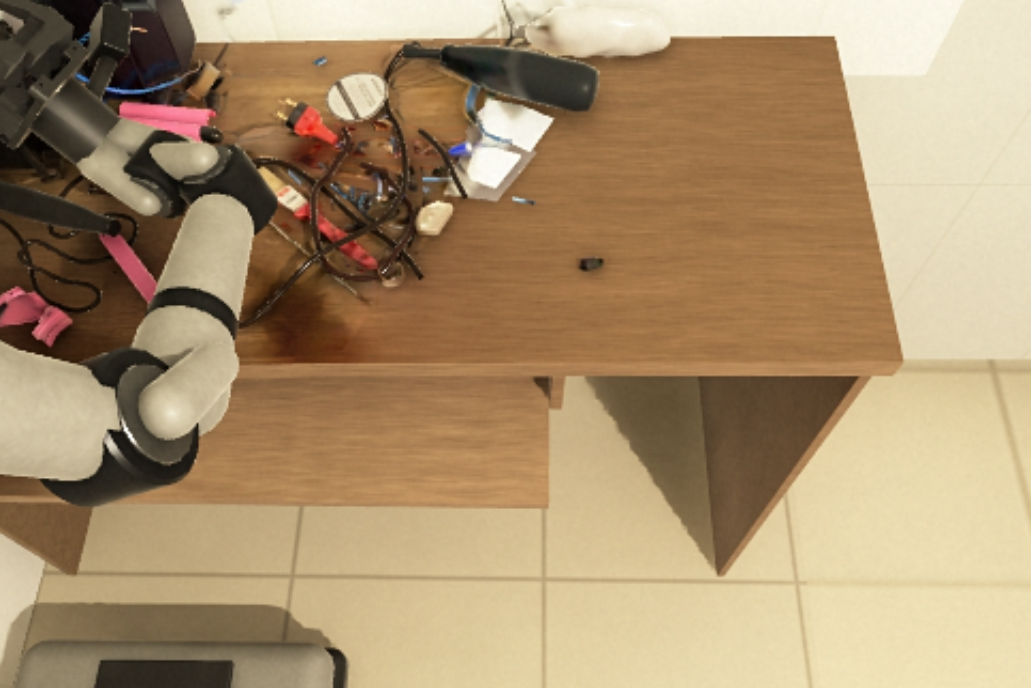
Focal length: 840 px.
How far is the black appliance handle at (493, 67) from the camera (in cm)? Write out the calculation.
True size ≈ 23.9 cm
Opposite edges: (401, 47), (597, 91)
Apparent size = √((597 − 401)² + (91 − 47)²) = 201 px
Depth = focal length × true size ÷ apparent size = 840 × 23.9 ÷ 201 = 99.9 cm
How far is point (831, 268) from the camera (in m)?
0.88
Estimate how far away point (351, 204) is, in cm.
91.5
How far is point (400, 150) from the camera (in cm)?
94.7
